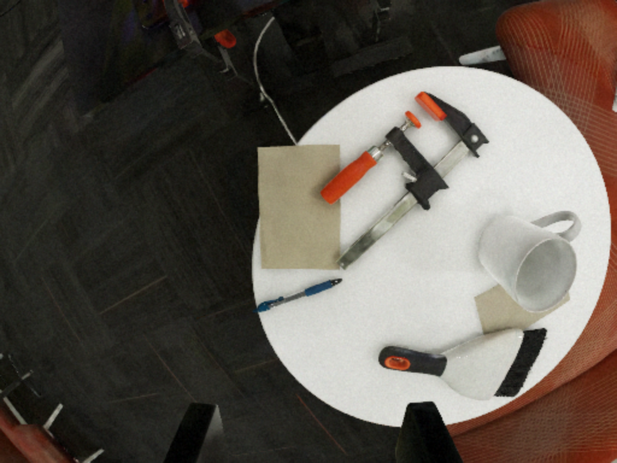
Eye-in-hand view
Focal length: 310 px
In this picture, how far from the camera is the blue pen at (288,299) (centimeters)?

43.1

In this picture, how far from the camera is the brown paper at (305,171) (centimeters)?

39.2

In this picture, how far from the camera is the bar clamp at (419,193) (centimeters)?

36.4

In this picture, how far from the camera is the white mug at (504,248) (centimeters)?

30.4

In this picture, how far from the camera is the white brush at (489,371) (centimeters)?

40.1

